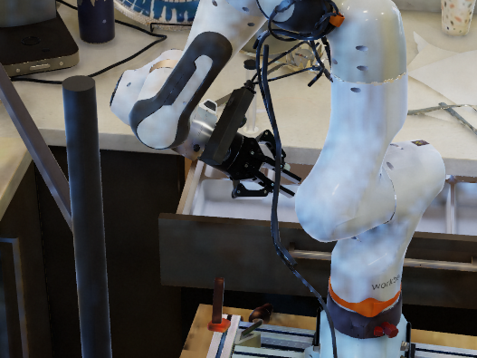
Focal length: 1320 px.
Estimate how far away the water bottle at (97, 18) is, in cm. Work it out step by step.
Actual span ≈ 7.7 cm
Endpoints: (78, 20), (114, 18)
Apparent span = sqrt((114 - 78)^2 + (20 - 18)^2) = 36 px
Depth = focal length * actual span / apparent span = 1320 * 7.7 / 36 = 282.3 cm
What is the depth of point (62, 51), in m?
2.700
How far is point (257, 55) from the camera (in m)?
1.979
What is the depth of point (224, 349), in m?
2.185
